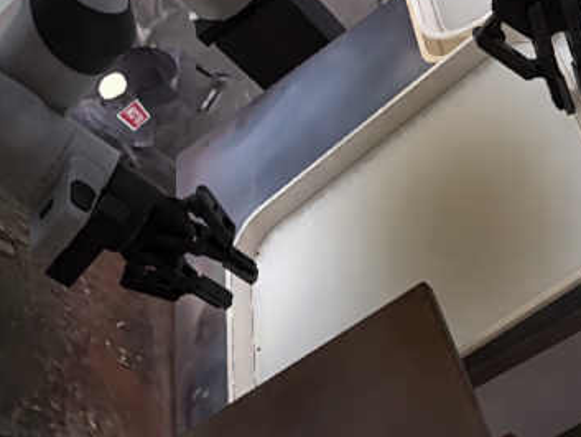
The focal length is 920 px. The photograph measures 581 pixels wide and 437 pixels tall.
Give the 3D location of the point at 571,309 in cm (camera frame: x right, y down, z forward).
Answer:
(22.6, 7.3, 73.8)

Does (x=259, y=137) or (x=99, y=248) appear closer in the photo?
(x=99, y=248)

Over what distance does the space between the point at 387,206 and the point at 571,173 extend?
213mm

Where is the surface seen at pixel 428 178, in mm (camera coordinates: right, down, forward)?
(135, -39, 895)

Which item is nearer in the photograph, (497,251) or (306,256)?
(497,251)

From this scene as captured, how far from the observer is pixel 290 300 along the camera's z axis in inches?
37.84

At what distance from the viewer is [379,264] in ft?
2.899

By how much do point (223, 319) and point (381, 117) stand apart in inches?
11.21

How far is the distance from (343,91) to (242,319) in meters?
0.329

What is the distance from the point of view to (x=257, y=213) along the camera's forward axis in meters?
1.055

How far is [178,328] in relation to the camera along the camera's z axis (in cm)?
107.9

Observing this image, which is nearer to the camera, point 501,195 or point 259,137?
point 501,195

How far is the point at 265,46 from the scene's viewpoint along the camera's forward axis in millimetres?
1464

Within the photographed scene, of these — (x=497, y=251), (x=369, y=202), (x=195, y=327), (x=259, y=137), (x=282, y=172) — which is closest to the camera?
(x=497, y=251)

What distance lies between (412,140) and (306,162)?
0.191 m

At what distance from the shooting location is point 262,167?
3.818 feet

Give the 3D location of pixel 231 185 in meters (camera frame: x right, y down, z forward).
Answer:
(-0.077, -0.043, 1.188)

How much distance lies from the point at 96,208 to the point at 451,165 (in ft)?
1.105

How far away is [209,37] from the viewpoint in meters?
1.448

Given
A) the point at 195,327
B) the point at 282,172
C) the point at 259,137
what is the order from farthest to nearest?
1. the point at 259,137
2. the point at 282,172
3. the point at 195,327

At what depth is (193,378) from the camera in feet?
3.304

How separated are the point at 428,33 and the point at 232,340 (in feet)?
1.335

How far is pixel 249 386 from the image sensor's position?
92.5 cm
